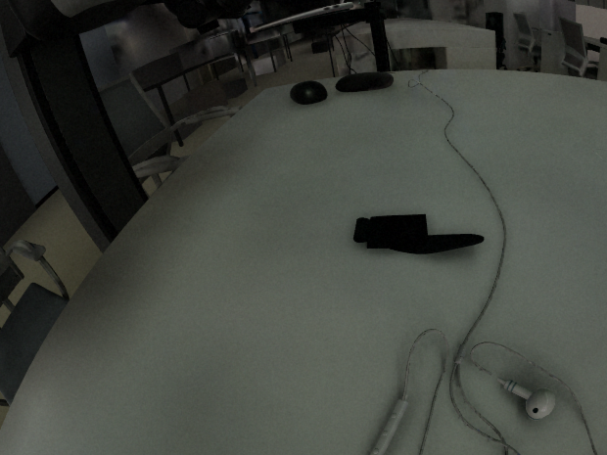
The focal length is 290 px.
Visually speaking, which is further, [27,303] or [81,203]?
[27,303]

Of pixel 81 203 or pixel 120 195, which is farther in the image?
pixel 120 195

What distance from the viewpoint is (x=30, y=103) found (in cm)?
31.2

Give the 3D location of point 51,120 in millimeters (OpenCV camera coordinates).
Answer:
(-447, -176, 348)

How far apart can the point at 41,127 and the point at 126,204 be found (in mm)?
249

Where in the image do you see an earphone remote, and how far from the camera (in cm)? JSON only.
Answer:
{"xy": [392, 423], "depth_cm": 10.6}

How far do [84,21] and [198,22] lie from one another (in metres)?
0.276

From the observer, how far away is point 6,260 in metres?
0.745

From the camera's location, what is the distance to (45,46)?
293mm

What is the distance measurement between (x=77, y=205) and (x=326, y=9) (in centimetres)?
71.9

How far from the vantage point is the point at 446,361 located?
122 mm

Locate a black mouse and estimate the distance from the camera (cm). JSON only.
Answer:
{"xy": [373, 82], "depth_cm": 48.8}

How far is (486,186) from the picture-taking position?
0.217 m

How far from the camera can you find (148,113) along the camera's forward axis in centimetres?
118.1

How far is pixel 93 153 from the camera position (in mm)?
449

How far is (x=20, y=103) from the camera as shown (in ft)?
1.036

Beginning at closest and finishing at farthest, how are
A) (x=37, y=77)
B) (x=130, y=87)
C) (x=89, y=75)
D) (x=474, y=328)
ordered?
1. (x=474, y=328)
2. (x=37, y=77)
3. (x=89, y=75)
4. (x=130, y=87)

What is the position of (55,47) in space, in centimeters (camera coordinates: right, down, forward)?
(-46.0, -31.3, 31.3)

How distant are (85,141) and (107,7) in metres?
0.263

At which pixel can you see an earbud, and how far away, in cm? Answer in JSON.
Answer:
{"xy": [536, 403], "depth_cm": 8.2}
